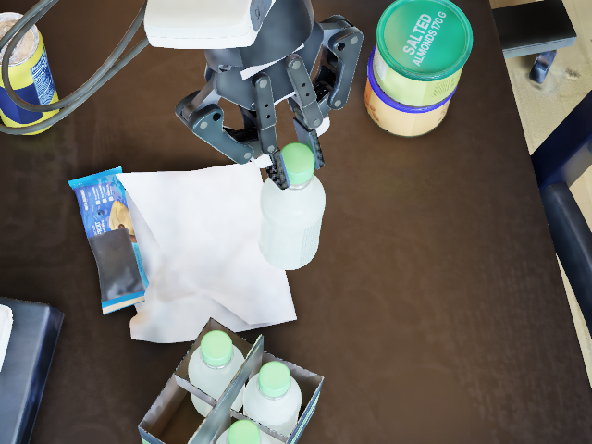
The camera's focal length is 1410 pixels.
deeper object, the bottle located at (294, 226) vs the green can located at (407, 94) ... the green can
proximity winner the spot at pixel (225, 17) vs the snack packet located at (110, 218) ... the spot at pixel (225, 17)
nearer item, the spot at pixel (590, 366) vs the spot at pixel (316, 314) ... the spot at pixel (316, 314)
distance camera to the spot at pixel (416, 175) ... 136 cm
